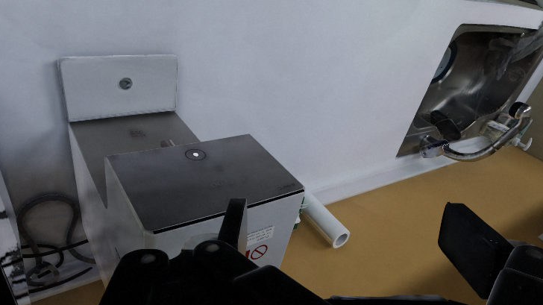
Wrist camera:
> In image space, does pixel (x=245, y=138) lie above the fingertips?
Yes.
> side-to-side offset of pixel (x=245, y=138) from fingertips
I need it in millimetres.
Around 66 millimetres left.
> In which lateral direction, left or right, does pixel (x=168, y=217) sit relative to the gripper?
Going by the photo, left.
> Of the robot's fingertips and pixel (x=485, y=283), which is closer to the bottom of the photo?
Pixel (x=485, y=283) is closer to the bottom edge than the robot's fingertips.
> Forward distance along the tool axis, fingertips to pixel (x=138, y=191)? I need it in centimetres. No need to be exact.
Roughly 16 centimetres.
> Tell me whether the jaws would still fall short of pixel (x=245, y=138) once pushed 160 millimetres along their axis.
yes
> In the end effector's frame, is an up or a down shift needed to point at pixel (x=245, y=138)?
You'd move down.
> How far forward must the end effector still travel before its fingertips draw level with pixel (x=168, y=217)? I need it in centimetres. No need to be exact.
I'd say 13 centimetres.
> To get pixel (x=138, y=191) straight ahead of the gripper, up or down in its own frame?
Shift down.
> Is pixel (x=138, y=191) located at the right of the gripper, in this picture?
no
